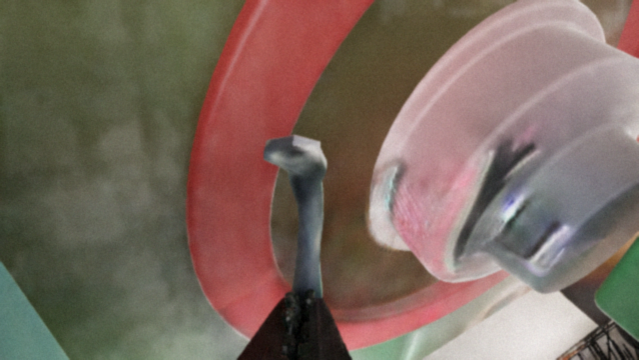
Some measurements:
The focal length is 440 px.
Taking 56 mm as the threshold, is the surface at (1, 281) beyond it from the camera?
yes
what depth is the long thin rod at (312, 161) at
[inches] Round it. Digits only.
3
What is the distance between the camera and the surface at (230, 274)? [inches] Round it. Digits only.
6
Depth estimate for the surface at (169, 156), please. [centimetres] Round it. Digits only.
11
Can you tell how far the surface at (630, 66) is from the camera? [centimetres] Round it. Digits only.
14
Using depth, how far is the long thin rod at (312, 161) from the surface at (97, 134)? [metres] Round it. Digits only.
0.06
